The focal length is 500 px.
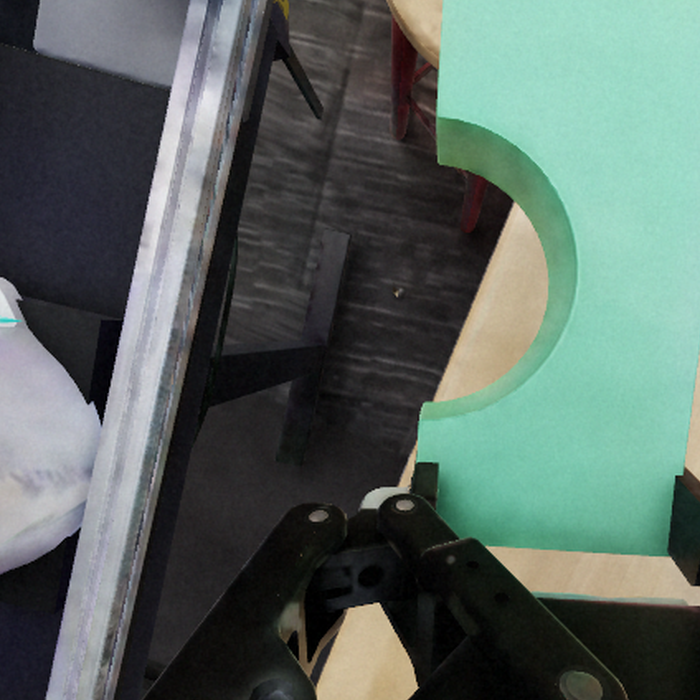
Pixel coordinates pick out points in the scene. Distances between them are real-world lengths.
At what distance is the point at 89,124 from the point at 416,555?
0.314m

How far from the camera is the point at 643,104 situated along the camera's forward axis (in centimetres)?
12.2

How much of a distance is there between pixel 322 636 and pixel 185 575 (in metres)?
1.423

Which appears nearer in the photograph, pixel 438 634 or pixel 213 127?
pixel 438 634

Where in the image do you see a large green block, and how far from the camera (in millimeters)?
(608, 368), 125 millimeters

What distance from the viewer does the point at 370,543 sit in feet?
0.346

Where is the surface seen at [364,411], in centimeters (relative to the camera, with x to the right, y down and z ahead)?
(5.3, 16.4, 125.4)

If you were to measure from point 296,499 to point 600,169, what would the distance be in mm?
1264

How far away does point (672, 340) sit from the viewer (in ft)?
0.397

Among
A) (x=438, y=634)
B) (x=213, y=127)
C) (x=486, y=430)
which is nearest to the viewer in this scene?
(x=438, y=634)

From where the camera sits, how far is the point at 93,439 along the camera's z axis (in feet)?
0.980

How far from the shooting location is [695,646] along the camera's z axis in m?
0.067

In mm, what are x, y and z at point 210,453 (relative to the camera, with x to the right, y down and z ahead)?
(-325, 272, 1331)

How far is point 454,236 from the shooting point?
3.921ft

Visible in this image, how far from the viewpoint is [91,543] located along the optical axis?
0.295 metres

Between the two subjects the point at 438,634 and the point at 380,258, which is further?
the point at 380,258

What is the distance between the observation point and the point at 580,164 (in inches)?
4.94

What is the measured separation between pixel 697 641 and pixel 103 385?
1.008ft
